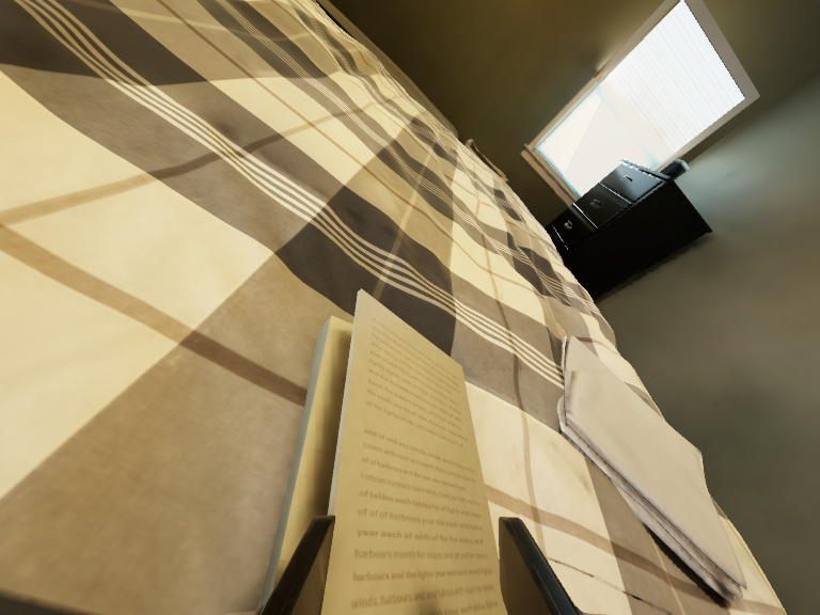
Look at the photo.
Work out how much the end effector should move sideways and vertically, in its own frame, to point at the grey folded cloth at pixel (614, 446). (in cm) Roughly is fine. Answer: 20 to the right, then 5 down
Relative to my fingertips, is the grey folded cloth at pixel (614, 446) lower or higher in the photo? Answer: higher
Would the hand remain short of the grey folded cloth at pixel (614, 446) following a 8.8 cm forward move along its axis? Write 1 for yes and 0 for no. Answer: 1
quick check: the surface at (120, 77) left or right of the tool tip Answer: left
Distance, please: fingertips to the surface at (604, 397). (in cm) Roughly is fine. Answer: 34
